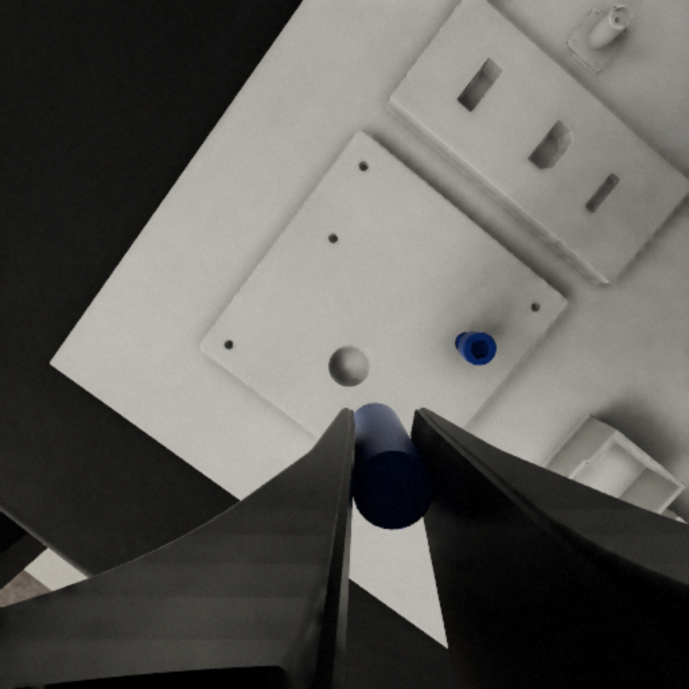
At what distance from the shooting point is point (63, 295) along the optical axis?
0.193 metres

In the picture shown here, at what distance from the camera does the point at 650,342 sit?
190 millimetres

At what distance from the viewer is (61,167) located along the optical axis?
0.186 metres

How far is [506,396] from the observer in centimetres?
19.3

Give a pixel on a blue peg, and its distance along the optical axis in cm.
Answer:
(378, 474), 8.6 cm

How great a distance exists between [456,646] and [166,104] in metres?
0.209

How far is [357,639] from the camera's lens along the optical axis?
0.216 metres

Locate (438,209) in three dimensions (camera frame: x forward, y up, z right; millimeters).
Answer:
(174, 54, 37)

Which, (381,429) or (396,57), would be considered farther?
(396,57)

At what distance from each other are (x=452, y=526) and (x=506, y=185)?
14.5cm

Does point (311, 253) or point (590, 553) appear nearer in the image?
point (590, 553)

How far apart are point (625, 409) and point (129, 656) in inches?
8.79

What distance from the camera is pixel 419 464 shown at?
0.086 metres

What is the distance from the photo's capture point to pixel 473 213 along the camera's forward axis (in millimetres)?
183

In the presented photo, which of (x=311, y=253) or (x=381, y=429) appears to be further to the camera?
(x=311, y=253)

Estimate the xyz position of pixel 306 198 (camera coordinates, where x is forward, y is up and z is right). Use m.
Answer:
(0.182, 0.061, -0.016)

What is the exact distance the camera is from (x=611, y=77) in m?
0.176
